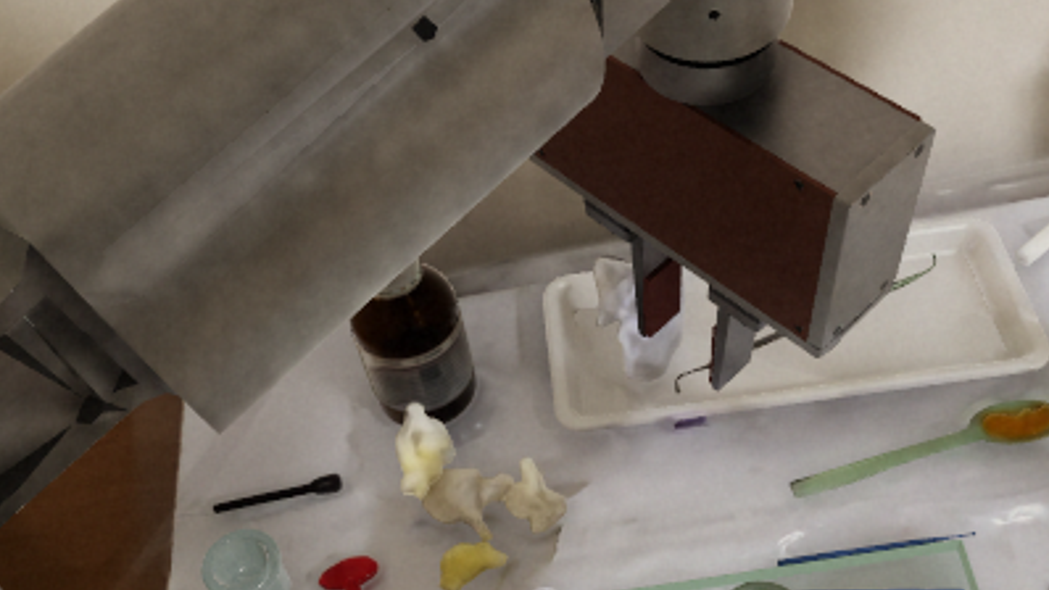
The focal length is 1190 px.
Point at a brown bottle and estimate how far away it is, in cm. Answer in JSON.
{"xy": [436, 346], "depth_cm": 55.7}
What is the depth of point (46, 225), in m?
0.190
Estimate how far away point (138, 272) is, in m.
0.194
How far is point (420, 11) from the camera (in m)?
0.204
